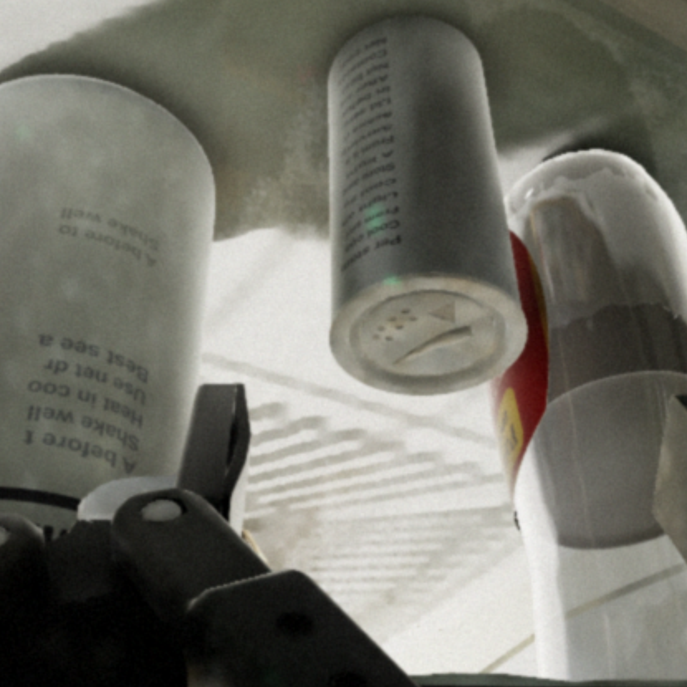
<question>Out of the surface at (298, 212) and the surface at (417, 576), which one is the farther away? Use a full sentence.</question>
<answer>Comparing how far the surface at (298, 212) and the surface at (417, 576) are from the camera, the farther is the surface at (417, 576).</answer>
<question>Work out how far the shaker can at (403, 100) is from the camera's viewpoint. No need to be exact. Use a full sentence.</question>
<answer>Along the camera's viewing axis, the shaker can at (403, 100) is 0.24 m out.</answer>
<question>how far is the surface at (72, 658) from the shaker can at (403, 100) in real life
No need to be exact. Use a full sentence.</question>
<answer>Measured in 3D, the distance from the shaker can at (403, 100) to the surface at (72, 658) is 0.16 m.</answer>
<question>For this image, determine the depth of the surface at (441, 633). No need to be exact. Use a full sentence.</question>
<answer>As far as I can tell, the surface at (441, 633) is 0.56 m from the camera.</answer>
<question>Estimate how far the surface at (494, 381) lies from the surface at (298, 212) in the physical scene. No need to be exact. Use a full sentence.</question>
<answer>The distance from the surface at (298, 212) to the surface at (494, 381) is 0.08 m.</answer>
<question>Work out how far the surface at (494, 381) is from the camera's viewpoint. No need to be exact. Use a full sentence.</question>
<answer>The estimated depth of the surface at (494, 381) from the camera is 0.28 m.</answer>
